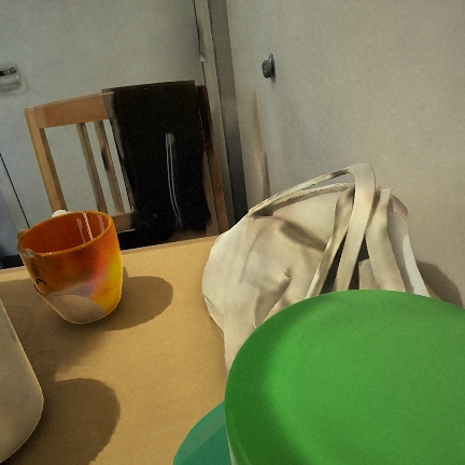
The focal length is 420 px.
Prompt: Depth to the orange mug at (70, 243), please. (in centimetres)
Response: approximately 43.7 cm

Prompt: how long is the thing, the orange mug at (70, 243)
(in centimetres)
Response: approximately 11.7 cm

